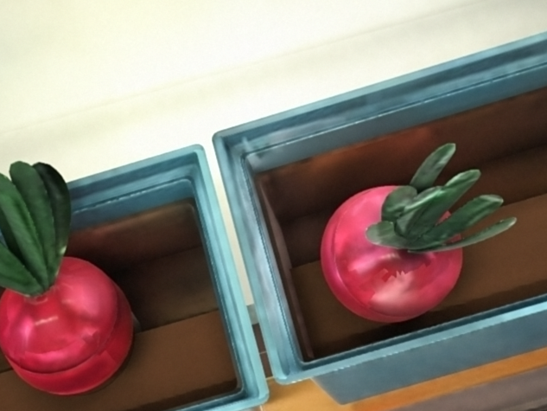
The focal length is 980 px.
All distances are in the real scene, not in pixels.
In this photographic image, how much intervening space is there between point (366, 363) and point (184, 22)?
96.4 cm

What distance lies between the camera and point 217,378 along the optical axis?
1.257 ft

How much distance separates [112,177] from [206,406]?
0.092m

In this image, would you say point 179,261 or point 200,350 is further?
point 179,261

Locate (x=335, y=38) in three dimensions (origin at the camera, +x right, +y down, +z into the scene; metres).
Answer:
(0.077, -0.207, 1.228)

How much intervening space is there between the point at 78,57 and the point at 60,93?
0.054m

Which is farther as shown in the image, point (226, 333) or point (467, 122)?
point (467, 122)

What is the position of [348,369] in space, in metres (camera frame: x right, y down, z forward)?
(0.028, 0.060, 0.362)

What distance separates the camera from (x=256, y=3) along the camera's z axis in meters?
1.264

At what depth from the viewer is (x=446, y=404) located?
0.479 metres

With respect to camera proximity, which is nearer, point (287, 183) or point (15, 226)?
point (15, 226)

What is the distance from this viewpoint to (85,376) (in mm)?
362

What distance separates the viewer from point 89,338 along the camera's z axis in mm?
354

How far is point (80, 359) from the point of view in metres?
0.355

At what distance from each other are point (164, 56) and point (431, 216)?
981mm

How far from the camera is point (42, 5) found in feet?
4.296

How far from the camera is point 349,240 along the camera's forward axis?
0.345 m
